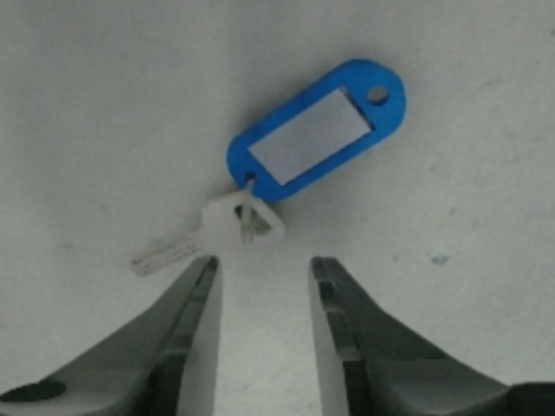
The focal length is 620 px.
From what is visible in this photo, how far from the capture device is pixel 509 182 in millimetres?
175

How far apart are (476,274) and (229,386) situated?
104 millimetres

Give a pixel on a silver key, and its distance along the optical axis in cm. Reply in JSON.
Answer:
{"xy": [217, 215], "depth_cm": 17.4}

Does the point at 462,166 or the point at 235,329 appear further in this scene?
the point at 235,329

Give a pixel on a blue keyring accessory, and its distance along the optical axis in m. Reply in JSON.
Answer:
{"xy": [307, 153], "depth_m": 0.161}

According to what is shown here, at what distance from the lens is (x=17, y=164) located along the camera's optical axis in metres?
0.167

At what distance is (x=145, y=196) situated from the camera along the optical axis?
0.175 metres

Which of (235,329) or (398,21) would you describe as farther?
(235,329)

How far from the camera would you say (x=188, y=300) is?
4.50 inches

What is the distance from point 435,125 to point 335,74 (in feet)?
0.105

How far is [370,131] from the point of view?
0.157 metres

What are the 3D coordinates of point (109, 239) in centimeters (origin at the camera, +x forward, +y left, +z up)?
(18.6, 5.0, -1.0)

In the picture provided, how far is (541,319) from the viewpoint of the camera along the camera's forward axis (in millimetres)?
216

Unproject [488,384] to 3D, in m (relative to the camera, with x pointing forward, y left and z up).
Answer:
(0.076, -0.026, -0.022)

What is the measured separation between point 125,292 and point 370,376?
133 mm

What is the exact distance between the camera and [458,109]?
0.158m

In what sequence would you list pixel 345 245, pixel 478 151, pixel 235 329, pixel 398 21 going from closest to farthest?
pixel 398 21, pixel 478 151, pixel 345 245, pixel 235 329

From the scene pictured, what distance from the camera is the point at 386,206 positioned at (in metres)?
0.180
